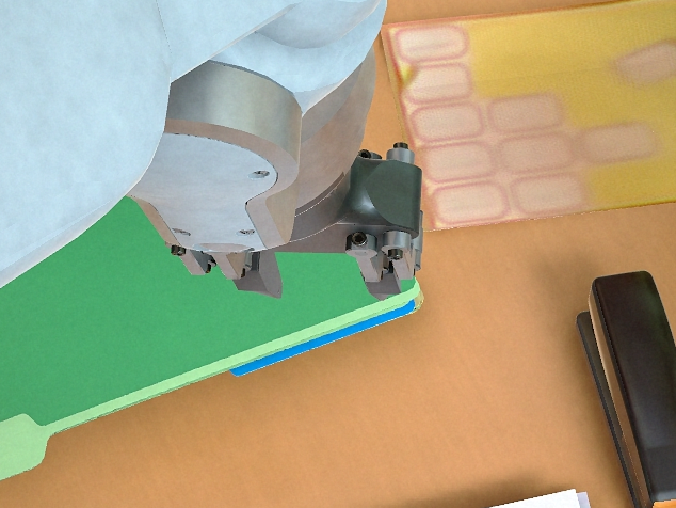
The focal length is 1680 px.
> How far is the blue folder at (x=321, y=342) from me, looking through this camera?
82.6 cm.
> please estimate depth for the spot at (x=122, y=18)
32.8 cm.
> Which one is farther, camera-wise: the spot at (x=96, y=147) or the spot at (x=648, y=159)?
The spot at (x=648, y=159).
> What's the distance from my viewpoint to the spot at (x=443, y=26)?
97.9 cm.
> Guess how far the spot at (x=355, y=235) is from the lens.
58.3 cm.
